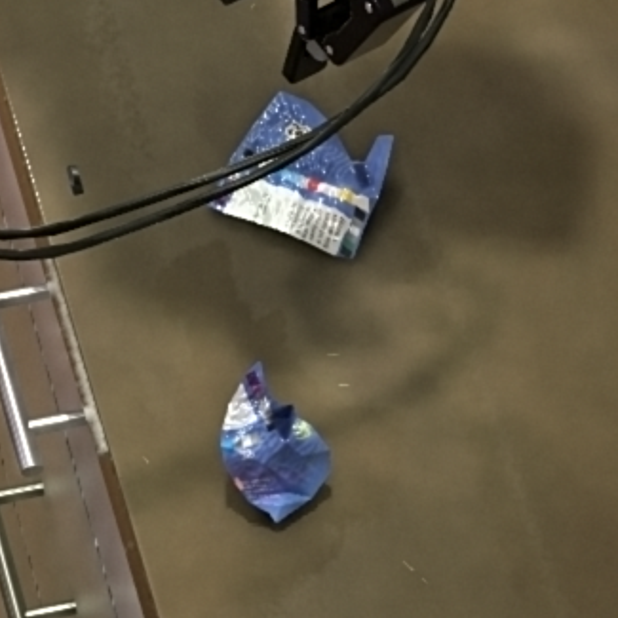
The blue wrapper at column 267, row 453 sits 141 cm from the camera.
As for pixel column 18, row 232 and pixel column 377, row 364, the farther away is pixel column 377, row 364.
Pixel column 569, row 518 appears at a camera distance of 145 cm.
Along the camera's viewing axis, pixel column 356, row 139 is 155 cm out.
